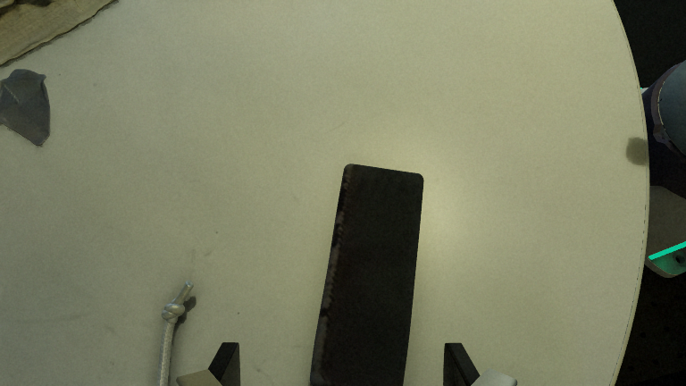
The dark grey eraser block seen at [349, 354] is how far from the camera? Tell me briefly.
Maybe 22.5 cm.
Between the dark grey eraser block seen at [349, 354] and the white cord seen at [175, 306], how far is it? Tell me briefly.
About 10.4 cm.
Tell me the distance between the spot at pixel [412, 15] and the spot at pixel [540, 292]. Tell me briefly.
Best guess: 22.3 cm.
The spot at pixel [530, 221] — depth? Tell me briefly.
I'd estimate 27.8 cm.
